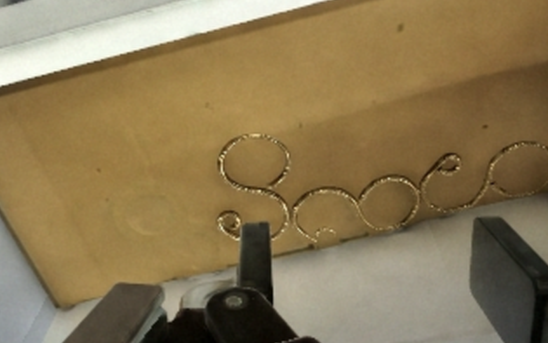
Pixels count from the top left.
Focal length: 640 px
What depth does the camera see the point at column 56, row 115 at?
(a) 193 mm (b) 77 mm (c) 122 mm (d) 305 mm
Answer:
d
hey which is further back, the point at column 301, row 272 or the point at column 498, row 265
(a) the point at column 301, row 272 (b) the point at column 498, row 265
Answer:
a
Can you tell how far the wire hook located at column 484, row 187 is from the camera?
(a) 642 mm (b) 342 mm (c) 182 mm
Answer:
b
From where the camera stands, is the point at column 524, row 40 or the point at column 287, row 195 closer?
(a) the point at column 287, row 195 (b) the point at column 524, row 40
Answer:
b
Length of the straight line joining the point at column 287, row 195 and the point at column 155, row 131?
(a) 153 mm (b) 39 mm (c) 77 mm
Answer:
c
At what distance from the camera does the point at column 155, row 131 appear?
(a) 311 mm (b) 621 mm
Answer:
a
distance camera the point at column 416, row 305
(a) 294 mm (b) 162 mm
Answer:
a
